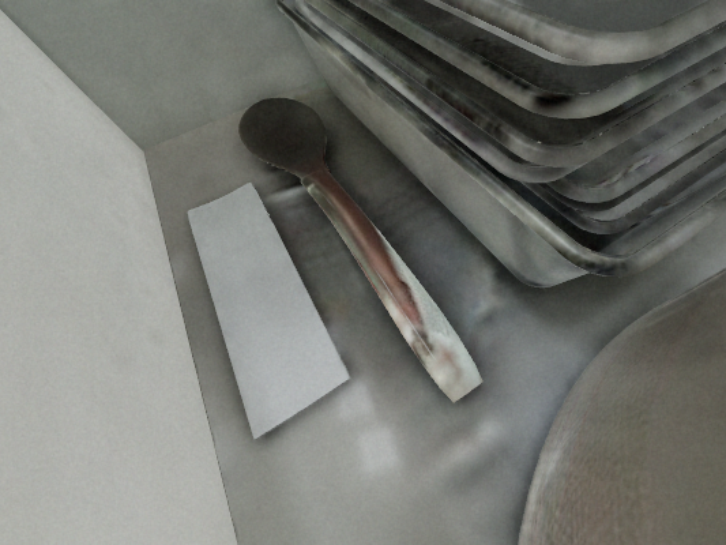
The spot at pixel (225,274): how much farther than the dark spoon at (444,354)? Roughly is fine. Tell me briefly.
Depth difference is 6 centimeters.
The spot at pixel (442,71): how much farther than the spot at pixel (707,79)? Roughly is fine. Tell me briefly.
Depth difference is 5 centimeters.
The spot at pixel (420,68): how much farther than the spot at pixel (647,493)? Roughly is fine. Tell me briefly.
Depth difference is 6 centimeters.
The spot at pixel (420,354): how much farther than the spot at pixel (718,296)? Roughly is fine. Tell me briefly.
Depth difference is 7 centimeters.
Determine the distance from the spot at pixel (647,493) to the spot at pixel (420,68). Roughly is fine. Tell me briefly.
They're about 14 centimeters apart.
